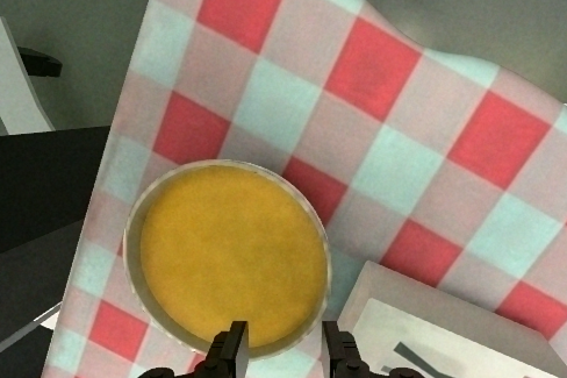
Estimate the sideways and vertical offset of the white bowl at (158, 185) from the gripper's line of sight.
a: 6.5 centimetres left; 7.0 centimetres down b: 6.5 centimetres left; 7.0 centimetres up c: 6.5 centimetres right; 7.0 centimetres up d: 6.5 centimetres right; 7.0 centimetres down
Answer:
b
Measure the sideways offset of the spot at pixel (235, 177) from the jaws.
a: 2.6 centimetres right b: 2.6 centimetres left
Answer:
b
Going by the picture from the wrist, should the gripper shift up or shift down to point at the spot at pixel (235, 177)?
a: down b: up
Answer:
b
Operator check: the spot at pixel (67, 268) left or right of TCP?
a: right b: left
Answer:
b
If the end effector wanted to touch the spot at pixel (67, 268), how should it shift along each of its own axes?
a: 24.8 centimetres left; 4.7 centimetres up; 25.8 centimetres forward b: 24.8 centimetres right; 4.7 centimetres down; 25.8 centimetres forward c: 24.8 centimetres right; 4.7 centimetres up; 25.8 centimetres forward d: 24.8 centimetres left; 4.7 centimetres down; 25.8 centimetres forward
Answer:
d
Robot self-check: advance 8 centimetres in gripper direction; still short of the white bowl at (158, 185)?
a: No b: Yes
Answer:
a
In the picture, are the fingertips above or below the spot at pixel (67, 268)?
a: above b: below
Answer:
b
